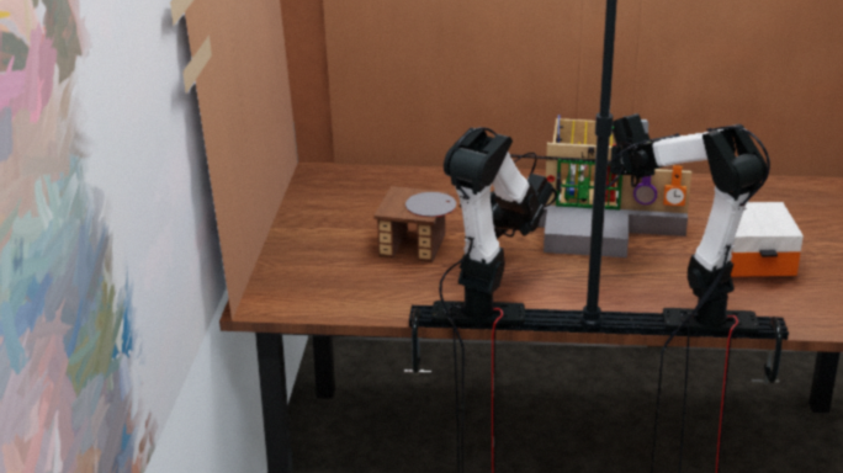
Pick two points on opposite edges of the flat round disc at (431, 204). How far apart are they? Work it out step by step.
True span ≈ 11.9 cm
Endpoints: (405, 204), (455, 204)
Apparent span = 455 − 405 = 50 px
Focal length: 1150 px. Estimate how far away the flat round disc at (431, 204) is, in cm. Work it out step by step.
Depth = focal length × true span / apparent span = 1150 × 11.9 / 50 = 273.7 cm
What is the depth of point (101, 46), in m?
1.81
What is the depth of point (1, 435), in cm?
149.3
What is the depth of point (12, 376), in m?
1.52
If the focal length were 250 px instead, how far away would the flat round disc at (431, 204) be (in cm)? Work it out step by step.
Depth = focal length × true span / apparent span = 250 × 11.9 / 50 = 59.5 cm
